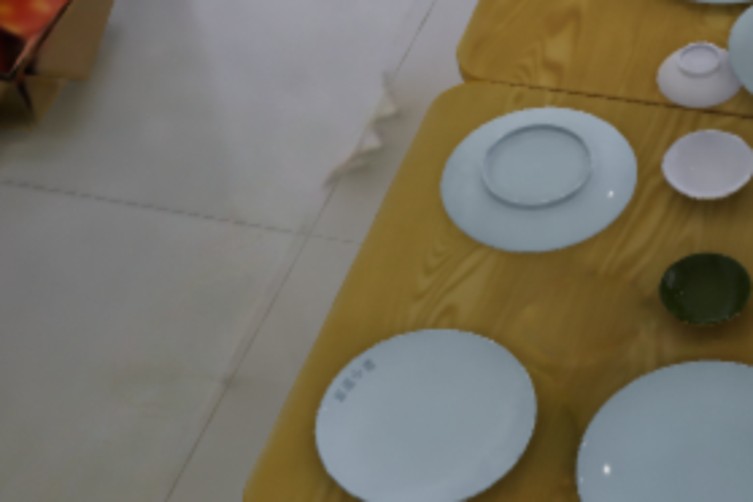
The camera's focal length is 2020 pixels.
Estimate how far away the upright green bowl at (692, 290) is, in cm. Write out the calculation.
Physical span ~ 9.0 cm
Opposite edges: (659, 290), (752, 290)
Span in pixels = 752 - 659 = 93 px
Depth = focal length * physical span / span in pixels = 2020 * 9.0 / 93 = 195.5 cm
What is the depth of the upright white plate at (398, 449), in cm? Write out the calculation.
Physical span ~ 20.5 cm
Opposite edges: (315, 419), (534, 419)
Span in pixels = 534 - 315 = 219 px
Depth = focal length * physical span / span in pixels = 2020 * 20.5 / 219 = 189.1 cm
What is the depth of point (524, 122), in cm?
214.8
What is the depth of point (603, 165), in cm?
209.3
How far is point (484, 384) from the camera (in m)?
1.904
